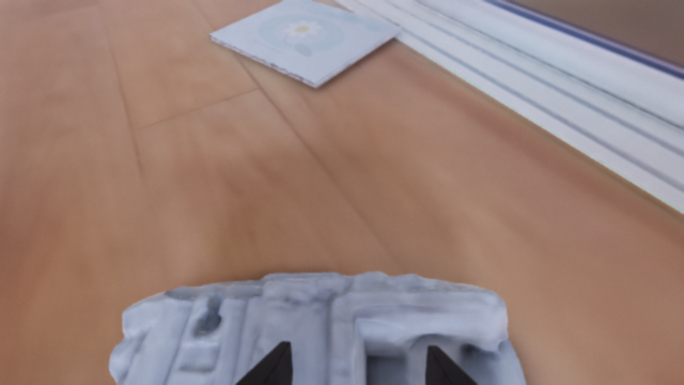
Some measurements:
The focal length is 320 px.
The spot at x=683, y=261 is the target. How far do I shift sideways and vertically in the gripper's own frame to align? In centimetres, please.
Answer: 23.5 cm right and 3.4 cm down.
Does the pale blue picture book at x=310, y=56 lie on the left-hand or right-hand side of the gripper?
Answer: Left.
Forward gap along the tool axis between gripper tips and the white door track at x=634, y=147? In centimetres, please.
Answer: 23.4 cm.
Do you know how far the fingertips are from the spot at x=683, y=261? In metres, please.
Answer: 0.274 m.
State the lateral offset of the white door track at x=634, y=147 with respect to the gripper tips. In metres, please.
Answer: 0.261 m right.
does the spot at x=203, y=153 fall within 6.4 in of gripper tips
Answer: No.
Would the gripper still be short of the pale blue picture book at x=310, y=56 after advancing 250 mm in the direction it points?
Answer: Yes.
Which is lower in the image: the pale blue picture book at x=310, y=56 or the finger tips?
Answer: The finger tips.
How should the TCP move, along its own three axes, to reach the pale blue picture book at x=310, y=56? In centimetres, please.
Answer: 6.6 cm left, 13.4 cm up and 37.6 cm forward.
